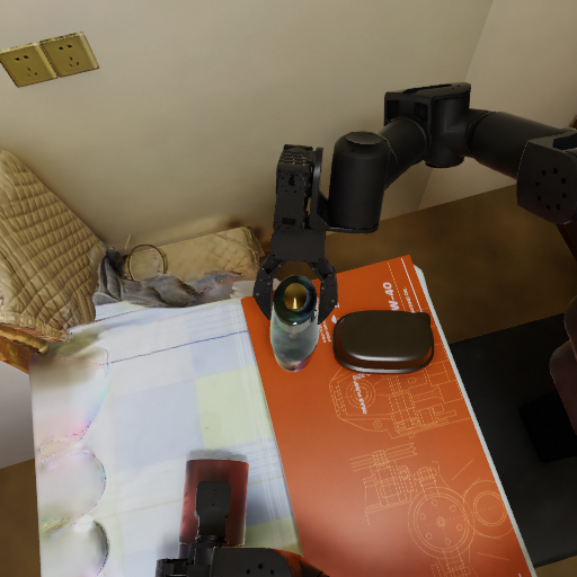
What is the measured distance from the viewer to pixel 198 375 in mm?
1051

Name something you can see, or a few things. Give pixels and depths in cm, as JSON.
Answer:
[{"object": "green clear container", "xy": [296, 318], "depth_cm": 82.4}, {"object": "dark oval container", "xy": [392, 343], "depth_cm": 100.3}]

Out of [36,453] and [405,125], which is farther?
[36,453]

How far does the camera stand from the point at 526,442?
1.379 meters

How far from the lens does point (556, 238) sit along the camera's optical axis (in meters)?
1.956

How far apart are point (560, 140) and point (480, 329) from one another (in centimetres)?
123.6

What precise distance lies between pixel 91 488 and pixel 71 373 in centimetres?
22.5

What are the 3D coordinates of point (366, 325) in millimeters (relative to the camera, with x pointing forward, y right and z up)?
(1018, 149, -70)

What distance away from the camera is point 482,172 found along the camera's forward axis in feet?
6.238

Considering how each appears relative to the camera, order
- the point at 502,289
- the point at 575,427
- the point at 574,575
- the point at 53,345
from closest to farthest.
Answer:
the point at 575,427 → the point at 53,345 → the point at 574,575 → the point at 502,289

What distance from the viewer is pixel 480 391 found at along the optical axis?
4.703 ft

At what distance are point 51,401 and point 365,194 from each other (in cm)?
73.4

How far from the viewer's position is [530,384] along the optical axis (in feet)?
4.711

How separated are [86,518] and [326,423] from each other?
0.461 metres

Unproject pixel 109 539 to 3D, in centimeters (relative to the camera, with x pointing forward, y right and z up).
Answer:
(93.8, -31.3, -43.9)

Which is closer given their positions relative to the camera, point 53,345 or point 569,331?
point 569,331

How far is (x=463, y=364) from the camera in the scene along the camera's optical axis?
4.802 ft

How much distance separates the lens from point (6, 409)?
1228 mm
